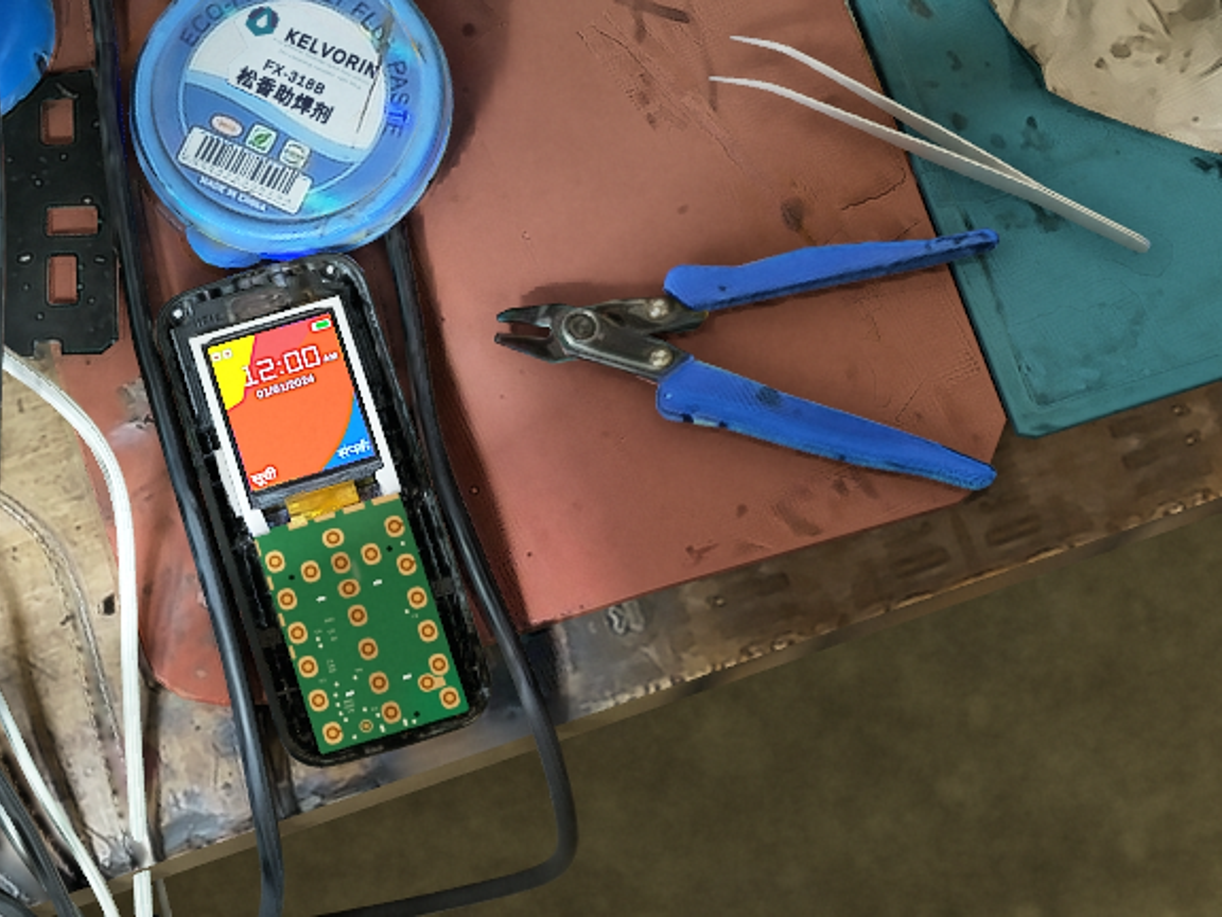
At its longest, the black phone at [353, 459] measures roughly 4.6 inches.
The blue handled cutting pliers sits 35.3 inches from the camera.
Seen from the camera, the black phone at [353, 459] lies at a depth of 34.9 inches.
